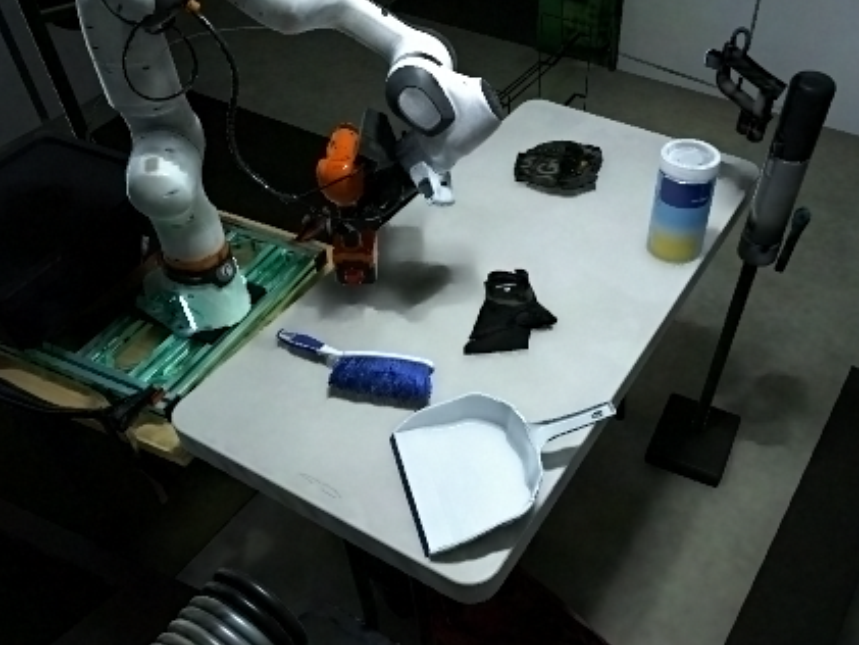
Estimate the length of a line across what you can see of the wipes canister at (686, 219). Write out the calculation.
Real size ≈ 10.7 cm
Opposite edges: (650, 213), (707, 223)
Size in the image = sqrt((707 - 650)^2 + (223 - 213)^2) = 58 px
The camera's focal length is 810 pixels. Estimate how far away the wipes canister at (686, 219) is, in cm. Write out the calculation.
Distance from the camera = focal length * real size / size in the image = 810 * 10.7 / 58 = 149.4 cm
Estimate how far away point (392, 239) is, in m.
1.62
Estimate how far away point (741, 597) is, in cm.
204.4
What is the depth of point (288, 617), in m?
0.85
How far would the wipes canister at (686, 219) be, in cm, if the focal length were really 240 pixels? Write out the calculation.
Distance from the camera = focal length * real size / size in the image = 240 * 10.7 / 58 = 44.3 cm
